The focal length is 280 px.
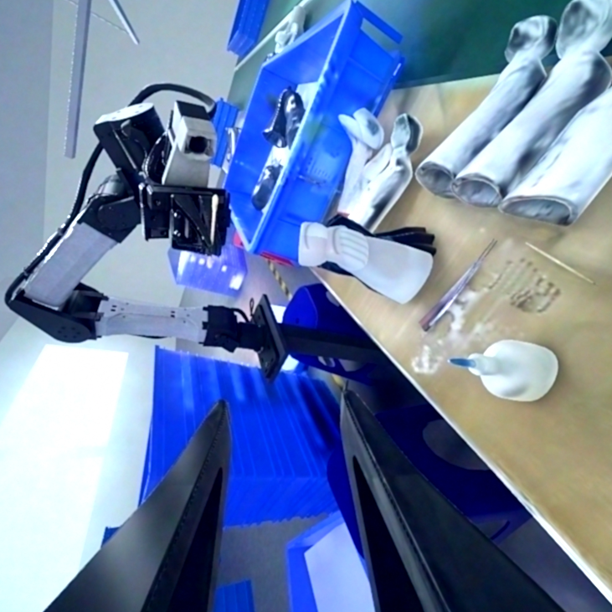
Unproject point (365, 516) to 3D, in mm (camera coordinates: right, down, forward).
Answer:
(15, 57, 82)

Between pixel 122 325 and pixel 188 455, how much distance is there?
0.54 m

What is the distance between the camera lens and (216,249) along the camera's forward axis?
284 mm

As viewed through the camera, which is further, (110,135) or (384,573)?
(110,135)

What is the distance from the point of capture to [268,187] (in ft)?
2.54

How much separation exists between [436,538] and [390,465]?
16mm

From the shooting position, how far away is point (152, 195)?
28.0 cm

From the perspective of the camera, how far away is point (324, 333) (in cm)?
77.4

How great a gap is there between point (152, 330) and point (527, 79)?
62.4cm

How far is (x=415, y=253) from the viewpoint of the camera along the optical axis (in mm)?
313

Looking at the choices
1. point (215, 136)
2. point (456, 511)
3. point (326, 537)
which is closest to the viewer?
point (456, 511)

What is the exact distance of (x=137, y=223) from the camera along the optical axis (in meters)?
0.37

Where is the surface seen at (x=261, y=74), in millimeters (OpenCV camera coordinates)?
(-144, -714, 836)

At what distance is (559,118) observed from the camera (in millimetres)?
235

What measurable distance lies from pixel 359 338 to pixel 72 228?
27.60 inches

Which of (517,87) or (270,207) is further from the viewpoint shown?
(270,207)

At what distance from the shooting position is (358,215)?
1.356 ft
